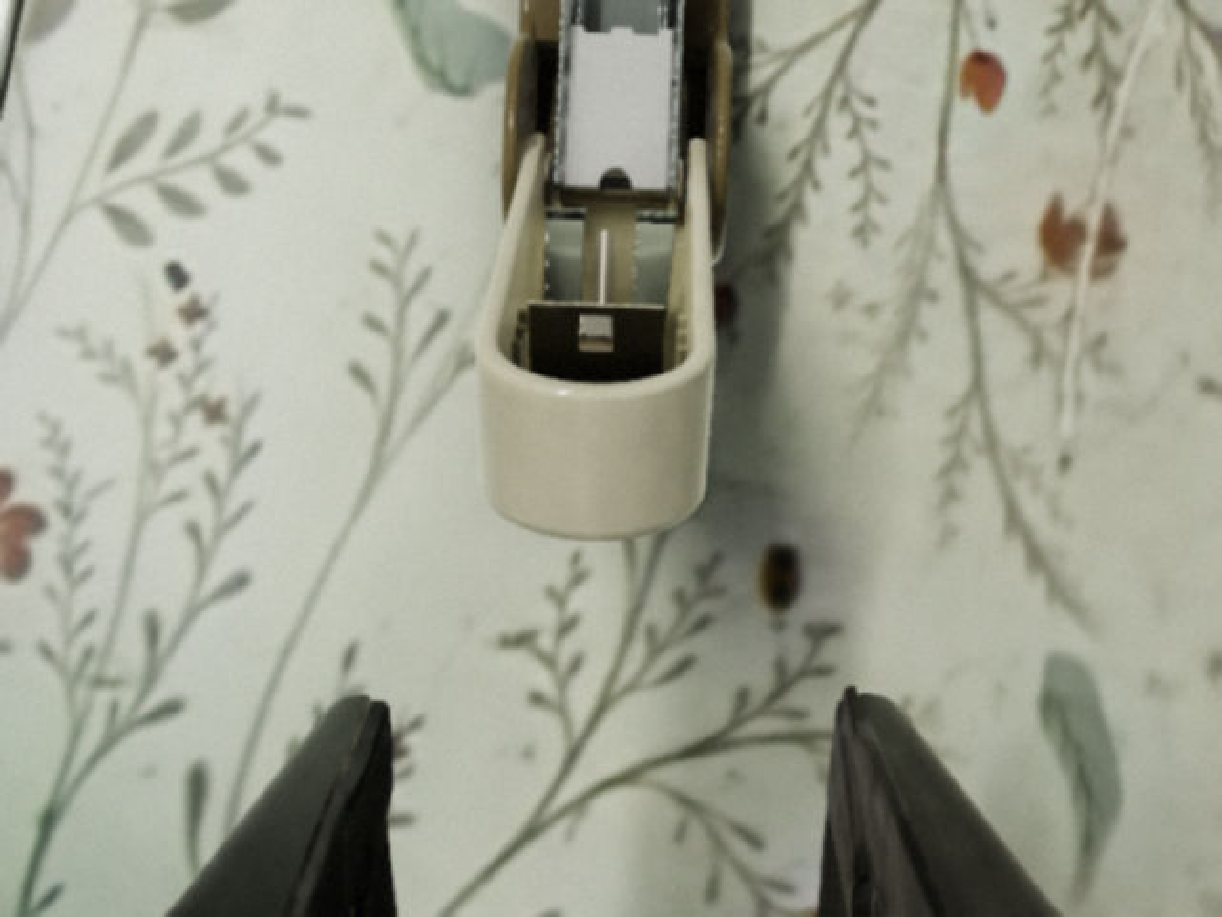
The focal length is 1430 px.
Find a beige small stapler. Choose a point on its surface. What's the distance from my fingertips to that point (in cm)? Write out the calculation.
Where the fingertips would meet: at (606, 755), depth ≈ 12.3 cm
Beige small stapler: at (619, 314), depth ≈ 12.9 cm
Ahead = object depth - fingertip depth = 12.9 - 12.3 = 0.6 cm
Right of the fingertips ≈ 0.1 cm
Down from the fingertips ≈ -3.8 cm
Total distance = √(ahead² + right² + down²) = √(0.6² + 0.1² + (-3.8)²) = 3.8 cm
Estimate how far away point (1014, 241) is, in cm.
19.2
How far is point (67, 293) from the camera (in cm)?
19.3
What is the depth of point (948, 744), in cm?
19.0
